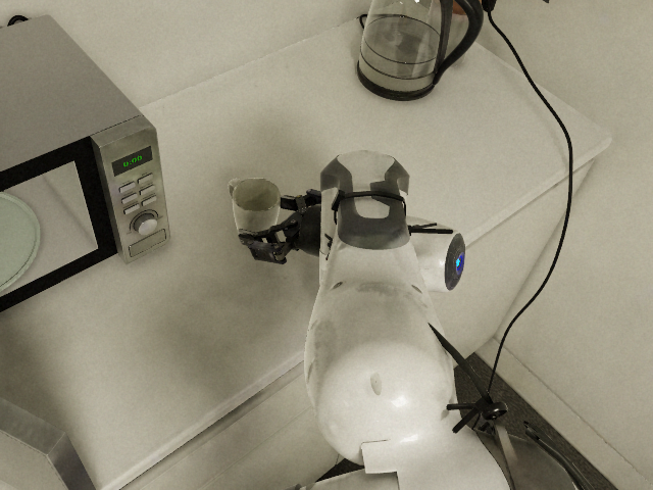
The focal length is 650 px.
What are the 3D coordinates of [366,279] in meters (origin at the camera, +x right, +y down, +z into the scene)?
(0.031, 0.027, 0.508)

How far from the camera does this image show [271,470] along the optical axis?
125.7cm

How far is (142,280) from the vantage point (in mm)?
979

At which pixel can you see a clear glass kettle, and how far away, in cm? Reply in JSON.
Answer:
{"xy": [388, 52], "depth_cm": 122.0}

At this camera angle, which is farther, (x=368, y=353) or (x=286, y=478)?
(x=286, y=478)

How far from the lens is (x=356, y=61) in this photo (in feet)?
4.471

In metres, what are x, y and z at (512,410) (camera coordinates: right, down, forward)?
(0.537, 0.478, 1.887)

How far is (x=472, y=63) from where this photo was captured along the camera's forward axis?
1.397m

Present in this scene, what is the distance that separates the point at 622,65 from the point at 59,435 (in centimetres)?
111.7

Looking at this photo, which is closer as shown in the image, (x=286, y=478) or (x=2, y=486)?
(x=2, y=486)

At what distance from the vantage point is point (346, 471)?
1733 mm

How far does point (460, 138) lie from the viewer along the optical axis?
1245 millimetres

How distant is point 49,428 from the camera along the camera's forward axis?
573 mm

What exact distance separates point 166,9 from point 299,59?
0.322m

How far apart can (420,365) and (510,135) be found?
95.2cm

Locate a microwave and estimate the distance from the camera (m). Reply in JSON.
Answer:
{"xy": [76, 202], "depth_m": 0.916}

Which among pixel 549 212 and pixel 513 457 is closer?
pixel 513 457

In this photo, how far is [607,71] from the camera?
1232mm

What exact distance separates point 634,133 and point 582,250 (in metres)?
0.329
